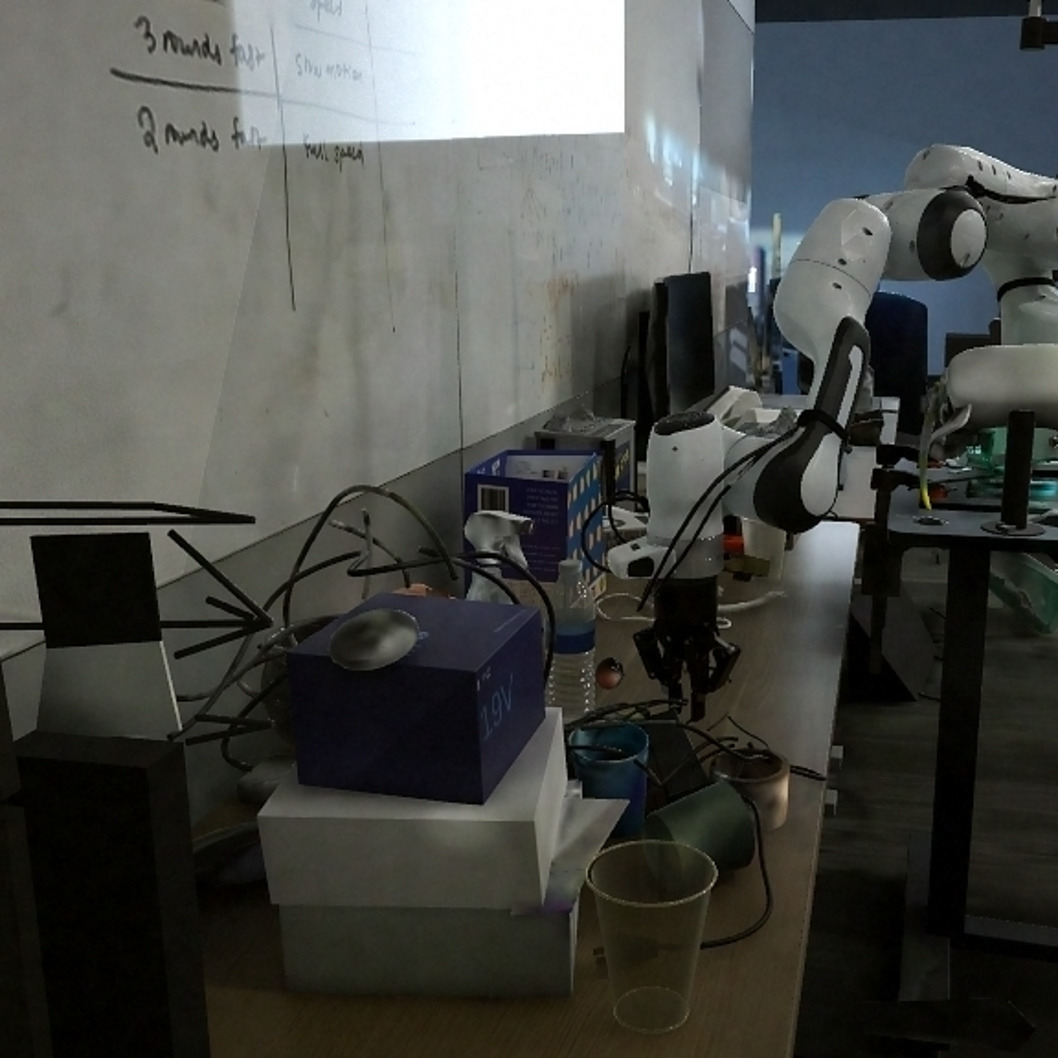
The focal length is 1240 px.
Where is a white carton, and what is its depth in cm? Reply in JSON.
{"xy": [500, 844], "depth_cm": 91.6}
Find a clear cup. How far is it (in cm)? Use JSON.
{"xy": [651, 996], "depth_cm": 89.4}
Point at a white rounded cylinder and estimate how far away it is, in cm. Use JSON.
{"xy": [1042, 384], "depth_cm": 155.5}
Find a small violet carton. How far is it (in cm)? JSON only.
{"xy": [395, 724], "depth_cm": 92.8}
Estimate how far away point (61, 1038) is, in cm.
80.8
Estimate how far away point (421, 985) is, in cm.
95.1
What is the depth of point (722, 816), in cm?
109.7
